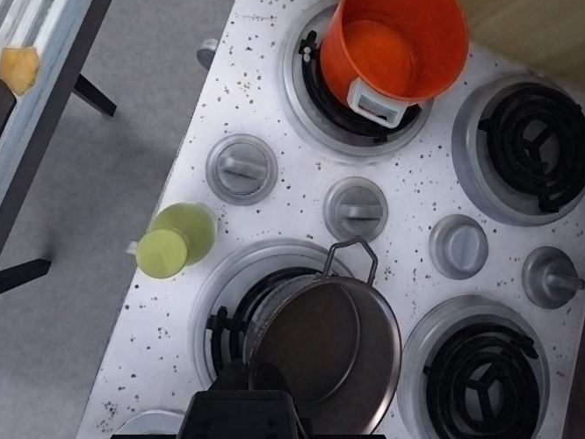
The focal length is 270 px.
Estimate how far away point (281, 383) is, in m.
0.12
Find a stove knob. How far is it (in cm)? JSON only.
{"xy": [240, 170], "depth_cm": 17.9}
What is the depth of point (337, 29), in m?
0.15
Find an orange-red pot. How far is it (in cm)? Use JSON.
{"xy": [395, 49], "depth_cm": 20.0}
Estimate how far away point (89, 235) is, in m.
0.73
